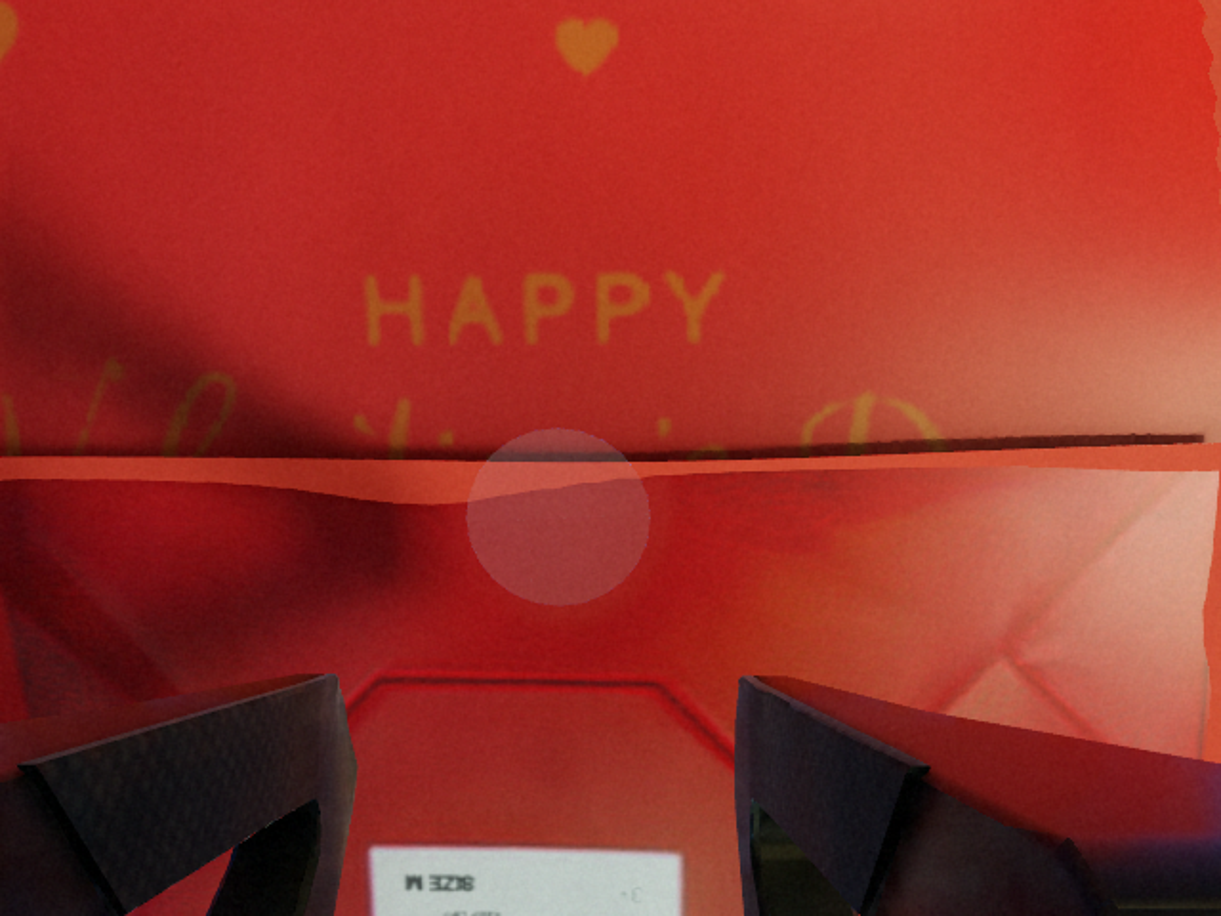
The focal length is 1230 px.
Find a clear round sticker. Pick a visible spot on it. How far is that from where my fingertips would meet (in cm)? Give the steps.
Where the fingertips would meet: pixel (543, 741), depth ≈ 11.8 cm
Clear round sticker: pixel (525, 520), depth ≈ 15.9 cm
Forward = object depth − fingertip depth = 15.9 − 11.8 = 4.1 cm
Right of the fingertips ≈ -0.4 cm
Down from the fingertips ≈ -1.9 cm
Total distance = √(forward² + right² + down²) = √(4.1² + (-0.4)² + (-1.9)²) = 4.5 cm
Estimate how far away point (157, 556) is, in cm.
16.6
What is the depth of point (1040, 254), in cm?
16.0
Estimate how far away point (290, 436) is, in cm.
16.7
